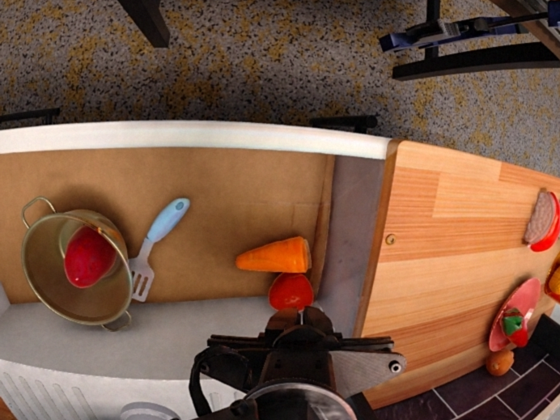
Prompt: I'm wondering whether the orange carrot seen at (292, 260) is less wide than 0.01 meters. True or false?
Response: False

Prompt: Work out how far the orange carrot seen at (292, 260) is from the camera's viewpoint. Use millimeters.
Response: 231 millimeters

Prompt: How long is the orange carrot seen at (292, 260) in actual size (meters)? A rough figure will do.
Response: 0.06 meters

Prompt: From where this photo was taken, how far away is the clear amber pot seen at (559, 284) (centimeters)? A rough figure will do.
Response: 26 centimeters

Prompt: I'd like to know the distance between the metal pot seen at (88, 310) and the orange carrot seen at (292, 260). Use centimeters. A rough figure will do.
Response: 18 centimeters

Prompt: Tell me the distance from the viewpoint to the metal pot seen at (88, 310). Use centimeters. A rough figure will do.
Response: 18 centimeters

